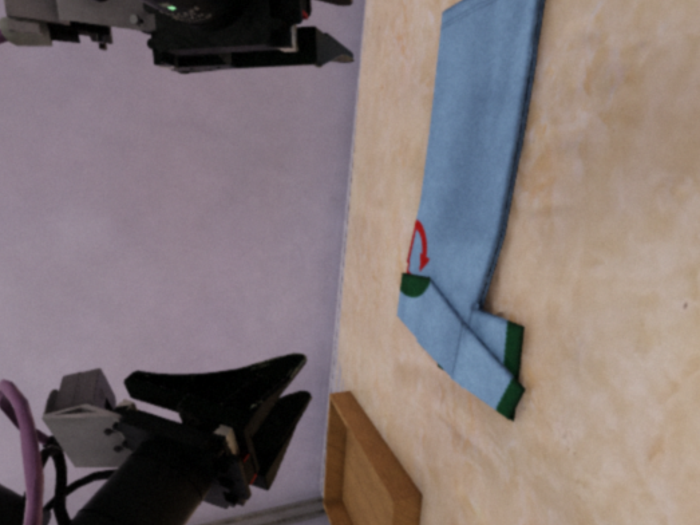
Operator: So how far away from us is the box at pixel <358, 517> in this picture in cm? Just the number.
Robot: 74.6
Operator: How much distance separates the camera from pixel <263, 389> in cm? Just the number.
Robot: 33.7
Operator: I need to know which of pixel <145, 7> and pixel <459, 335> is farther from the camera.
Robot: pixel <459, 335>
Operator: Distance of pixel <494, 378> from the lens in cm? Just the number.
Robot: 37.1
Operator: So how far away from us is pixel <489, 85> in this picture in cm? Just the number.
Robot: 39.0
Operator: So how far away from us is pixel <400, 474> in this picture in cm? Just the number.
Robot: 56.7
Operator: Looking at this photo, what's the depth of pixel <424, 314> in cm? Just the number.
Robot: 47.5
